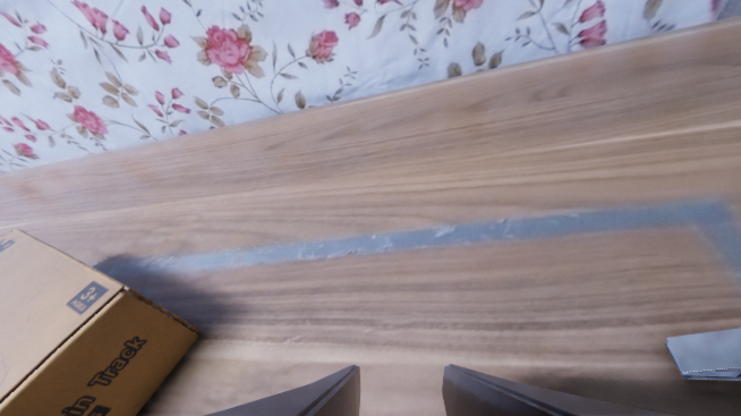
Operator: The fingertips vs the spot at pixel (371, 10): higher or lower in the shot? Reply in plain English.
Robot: In the shot, the fingertips appear lower than the spot at pixel (371, 10).
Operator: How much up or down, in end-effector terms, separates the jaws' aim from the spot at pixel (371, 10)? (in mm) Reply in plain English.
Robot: A correction of 172 millimeters up.
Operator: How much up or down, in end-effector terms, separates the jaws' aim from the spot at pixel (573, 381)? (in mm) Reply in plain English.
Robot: A correction of 46 millimeters down.
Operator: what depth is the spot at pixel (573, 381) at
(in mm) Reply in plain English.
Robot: It's roughly 147 millimeters from the lens.
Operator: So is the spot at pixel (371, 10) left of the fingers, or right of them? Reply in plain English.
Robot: From what I can see, left.
